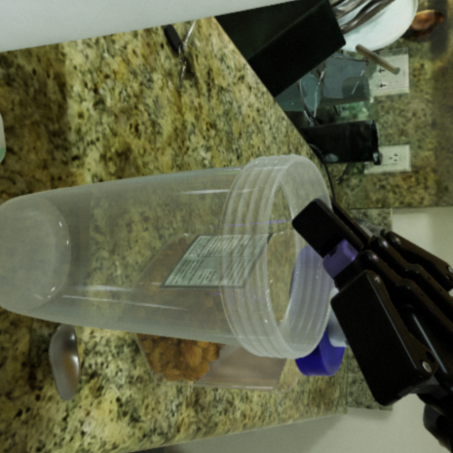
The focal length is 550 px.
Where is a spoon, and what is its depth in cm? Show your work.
Position in the image: (69, 371)
Edge pixels: (58, 325), (70, 399)
Size in pixels = sqrt((70 - 58)^2 + (399 - 325)^2) = 75 px
Physical size: about 5.3 cm
Distance = focal length * physical size / size in pixels = 550 * 5.3 / 75 = 38.9 cm
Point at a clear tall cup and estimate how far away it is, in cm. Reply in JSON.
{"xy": [48, 253], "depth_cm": 28.2}
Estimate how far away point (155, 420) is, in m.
0.53
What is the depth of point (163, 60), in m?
0.57
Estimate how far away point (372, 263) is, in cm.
28.7
